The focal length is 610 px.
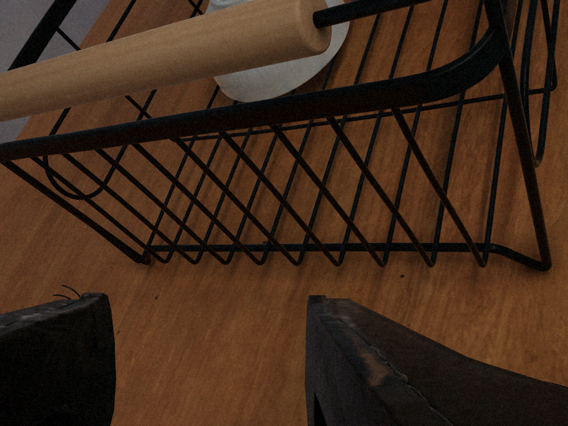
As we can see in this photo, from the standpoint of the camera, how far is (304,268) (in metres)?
0.383

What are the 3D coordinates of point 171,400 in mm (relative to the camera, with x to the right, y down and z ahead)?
(-69, 114, 375)

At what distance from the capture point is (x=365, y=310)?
0.210 ft

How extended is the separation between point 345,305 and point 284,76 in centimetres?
38.9

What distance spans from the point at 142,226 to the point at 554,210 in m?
0.306

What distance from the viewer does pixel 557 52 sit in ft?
1.256

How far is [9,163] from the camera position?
1.129ft

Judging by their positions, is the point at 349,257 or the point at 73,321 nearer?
the point at 73,321

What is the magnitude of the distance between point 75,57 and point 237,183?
0.827ft

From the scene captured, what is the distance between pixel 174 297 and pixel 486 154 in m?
0.226

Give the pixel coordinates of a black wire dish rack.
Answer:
(172,52)

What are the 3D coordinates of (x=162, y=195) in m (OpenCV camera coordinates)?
(-0.100, -0.014, 0.503)

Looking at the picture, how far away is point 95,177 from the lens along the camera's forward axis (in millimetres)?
328

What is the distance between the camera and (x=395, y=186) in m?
0.386

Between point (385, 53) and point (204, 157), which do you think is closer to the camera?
point (385, 53)

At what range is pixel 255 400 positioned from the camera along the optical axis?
34.5 centimetres

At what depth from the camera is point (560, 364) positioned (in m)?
0.277

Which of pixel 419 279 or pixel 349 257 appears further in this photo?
pixel 349 257
